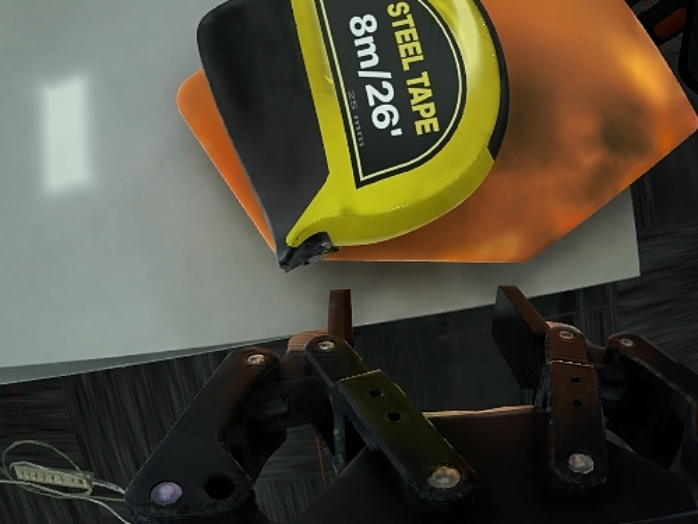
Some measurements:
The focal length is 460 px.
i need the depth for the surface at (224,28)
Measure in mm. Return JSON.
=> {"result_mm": 109}
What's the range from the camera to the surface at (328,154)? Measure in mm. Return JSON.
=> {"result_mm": 107}
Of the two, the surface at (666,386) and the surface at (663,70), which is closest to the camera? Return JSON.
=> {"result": "surface at (666,386)"}
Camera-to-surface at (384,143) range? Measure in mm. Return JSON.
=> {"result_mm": 105}
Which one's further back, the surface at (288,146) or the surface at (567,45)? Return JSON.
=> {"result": "surface at (567,45)"}
